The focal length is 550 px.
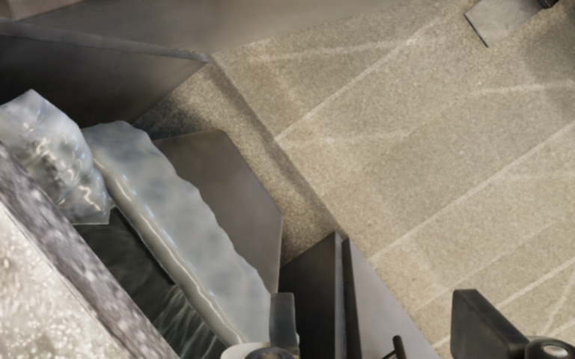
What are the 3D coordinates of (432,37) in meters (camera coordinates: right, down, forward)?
(0.271, -0.267, 1.023)

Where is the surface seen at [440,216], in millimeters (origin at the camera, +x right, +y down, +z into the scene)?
(304, 73, 1085)

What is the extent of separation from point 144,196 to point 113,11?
0.154 metres

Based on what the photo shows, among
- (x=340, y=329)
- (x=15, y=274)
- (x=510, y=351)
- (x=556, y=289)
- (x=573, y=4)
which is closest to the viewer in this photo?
(x=510, y=351)

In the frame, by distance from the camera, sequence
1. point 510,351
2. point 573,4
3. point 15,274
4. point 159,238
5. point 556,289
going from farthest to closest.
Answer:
1. point 556,289
2. point 573,4
3. point 159,238
4. point 15,274
5. point 510,351

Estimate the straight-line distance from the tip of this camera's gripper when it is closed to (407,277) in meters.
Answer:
0.984

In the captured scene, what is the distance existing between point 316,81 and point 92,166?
2.195 ft

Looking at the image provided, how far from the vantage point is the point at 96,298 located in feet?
0.815

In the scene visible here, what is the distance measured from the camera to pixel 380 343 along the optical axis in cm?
73.4

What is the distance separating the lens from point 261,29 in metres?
0.843

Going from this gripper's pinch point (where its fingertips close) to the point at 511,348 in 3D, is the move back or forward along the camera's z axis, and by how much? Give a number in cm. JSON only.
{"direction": "back", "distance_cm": 4.0}

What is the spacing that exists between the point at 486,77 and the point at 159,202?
0.765m

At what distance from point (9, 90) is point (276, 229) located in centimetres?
53.2

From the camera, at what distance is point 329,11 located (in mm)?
842

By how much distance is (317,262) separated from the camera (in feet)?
3.252

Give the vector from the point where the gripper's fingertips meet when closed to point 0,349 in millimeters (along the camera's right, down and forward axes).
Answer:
(-154, 33, 77)

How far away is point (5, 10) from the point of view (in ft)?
3.576

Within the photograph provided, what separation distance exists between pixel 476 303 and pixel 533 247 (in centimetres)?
102.8

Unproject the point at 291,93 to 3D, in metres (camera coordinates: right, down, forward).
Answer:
(0.008, -0.169, 1.067)

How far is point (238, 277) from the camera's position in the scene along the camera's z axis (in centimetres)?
52.0

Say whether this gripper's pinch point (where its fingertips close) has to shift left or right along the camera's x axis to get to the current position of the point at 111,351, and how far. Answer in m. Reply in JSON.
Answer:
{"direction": "left", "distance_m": 0.103}

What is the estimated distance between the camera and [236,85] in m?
1.075

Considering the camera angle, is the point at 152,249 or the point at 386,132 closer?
the point at 152,249

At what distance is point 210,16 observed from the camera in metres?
0.600

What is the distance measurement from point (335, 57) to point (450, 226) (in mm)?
403

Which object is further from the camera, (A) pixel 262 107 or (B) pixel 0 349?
(A) pixel 262 107

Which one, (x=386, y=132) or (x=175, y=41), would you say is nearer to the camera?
(x=175, y=41)
